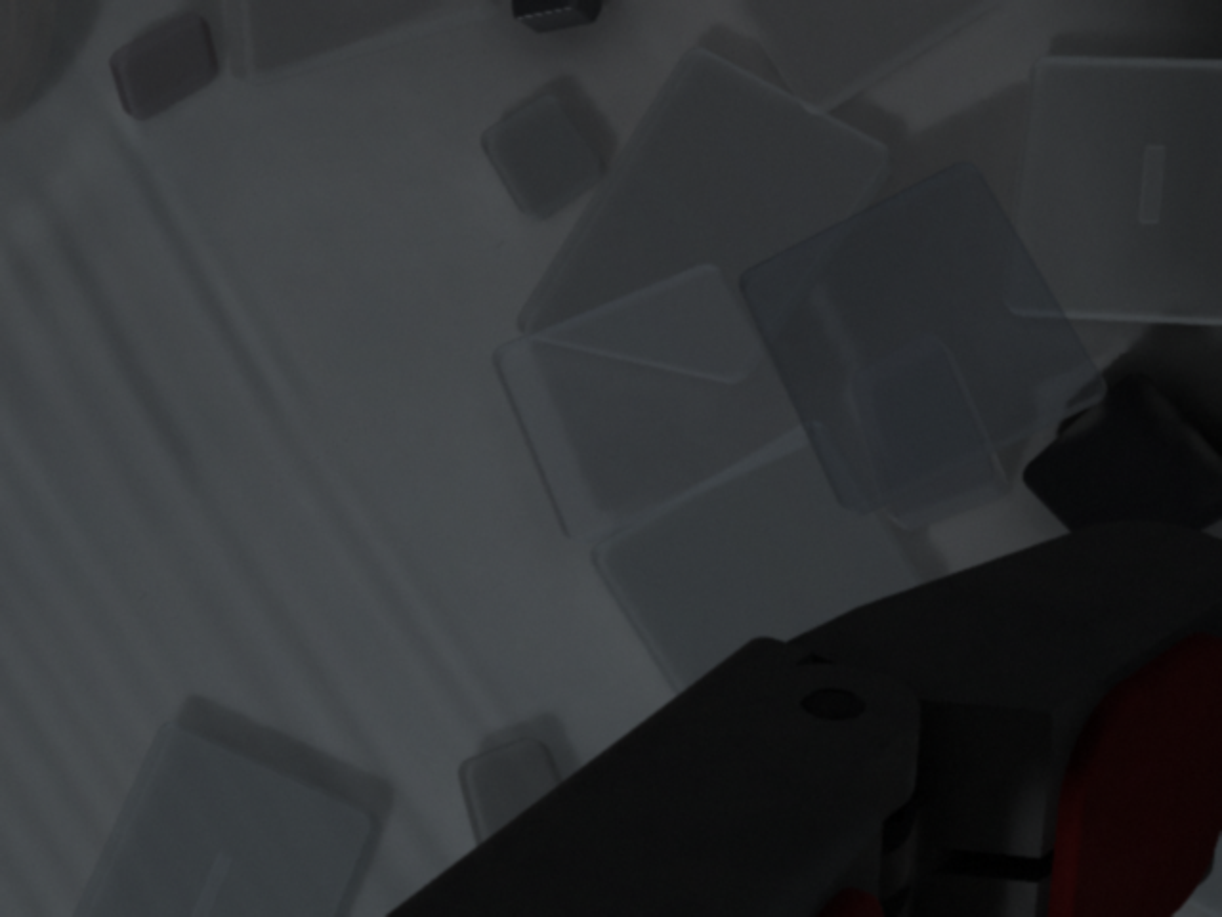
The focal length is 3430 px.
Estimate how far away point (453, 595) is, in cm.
44.7
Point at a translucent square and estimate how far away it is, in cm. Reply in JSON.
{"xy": [921, 293], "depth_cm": 42.0}
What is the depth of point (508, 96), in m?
0.458
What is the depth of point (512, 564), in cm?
44.5
